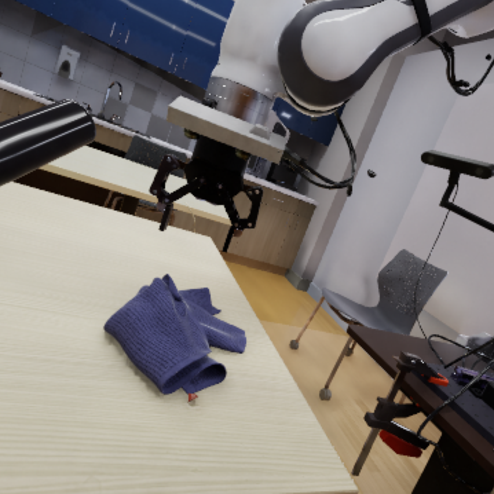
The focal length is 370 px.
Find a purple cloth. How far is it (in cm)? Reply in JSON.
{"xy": [152, 337], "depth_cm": 44.7}
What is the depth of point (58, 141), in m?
0.091
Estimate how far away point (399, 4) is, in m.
0.374
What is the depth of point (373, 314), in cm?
231.0
